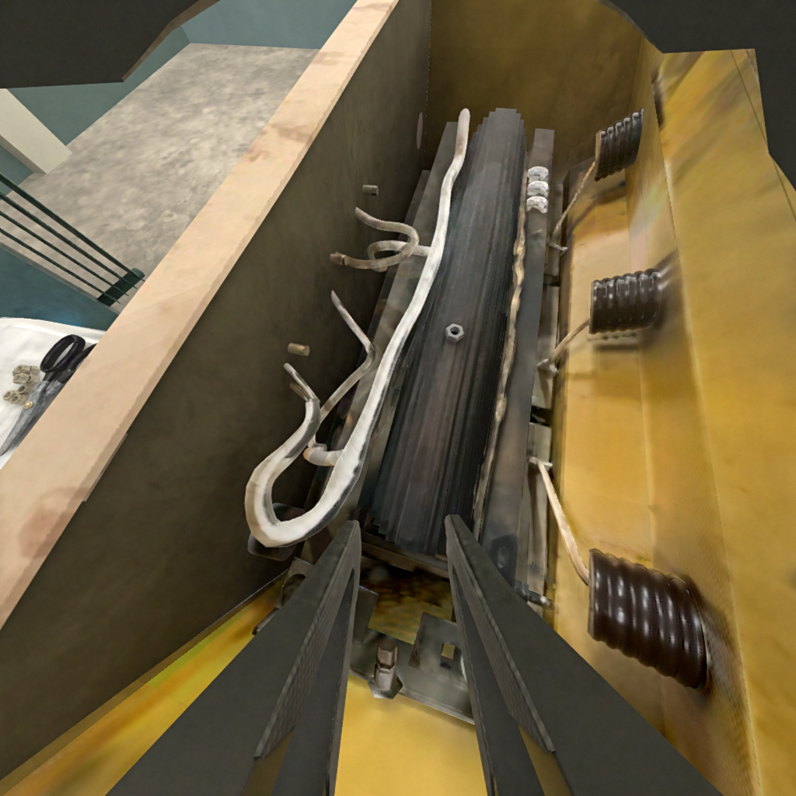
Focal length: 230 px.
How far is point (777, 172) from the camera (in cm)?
15.7
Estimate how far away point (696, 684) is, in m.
0.158
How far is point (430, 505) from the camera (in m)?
0.205
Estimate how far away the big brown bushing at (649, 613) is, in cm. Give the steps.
Real size: about 7.2 cm
Opposite edges: (627, 656), (670, 573)
Apparent size = sqrt((670 - 627)^2 + (656 - 573)^2) = 93 px
Distance = focal length * real size / apparent size = 230 * 7.2 / 93 = 17.8 cm
